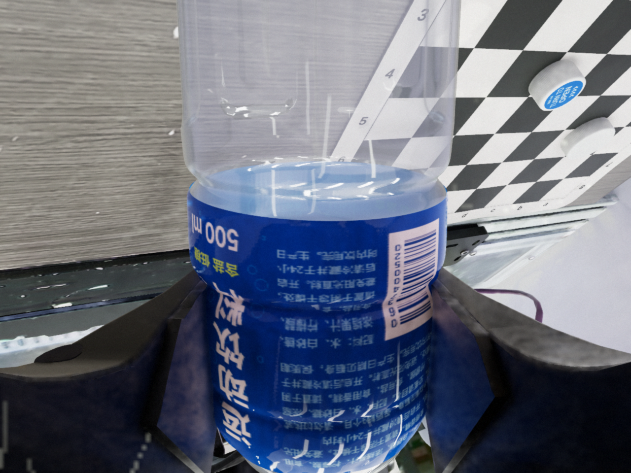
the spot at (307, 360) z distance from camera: 10.5 centimeters
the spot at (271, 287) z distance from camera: 10.1 centimeters
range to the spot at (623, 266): 62.9 centimeters
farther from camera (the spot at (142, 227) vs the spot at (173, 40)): The spot at (142, 227)
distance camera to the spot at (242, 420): 11.7 centimeters
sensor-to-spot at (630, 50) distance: 32.8 centimeters
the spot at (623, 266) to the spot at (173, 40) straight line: 62.0 centimeters
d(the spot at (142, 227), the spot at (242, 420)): 23.6 centimeters
